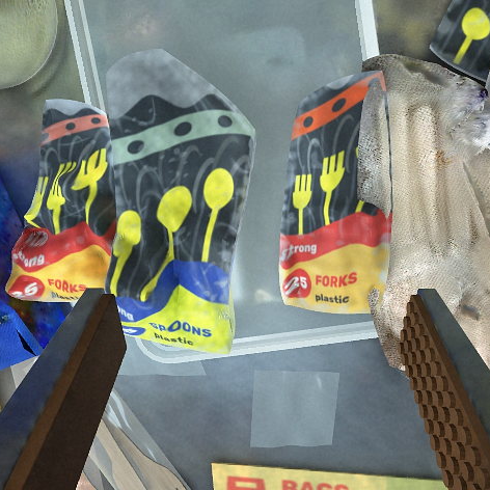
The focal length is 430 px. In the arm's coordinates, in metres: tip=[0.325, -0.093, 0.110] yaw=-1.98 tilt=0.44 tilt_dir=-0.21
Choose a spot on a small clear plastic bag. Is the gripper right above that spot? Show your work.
Small clear plastic bag: at (309, 399)
Where the gripper would land: (285, 234)
Offset right in the image ≈ 0.017 m
Offset up in the image ≈ -0.128 m
Image right, in the arm's axes = (cos(yaw), sin(yaw)) = (cos(-1.98), sin(-1.98)) = (-0.398, -0.917)
Image up, in the arm's axes = (-sin(yaw), cos(yaw)) = (0.917, -0.398)
Move = offset right · image right + offset up · image up = 0.017 · (-0.398, -0.917) + (-0.128) · (0.917, -0.398) = (-0.124, 0.035) m
New position = tip + move = (0.325, -0.093) + (-0.124, 0.035) = (0.201, -0.058) m
Distance to move = √((-0.124)² + 0.035²) = 0.129 m
Lined up (within 0.02 m)? 0.129 ≥ 0.02, so no
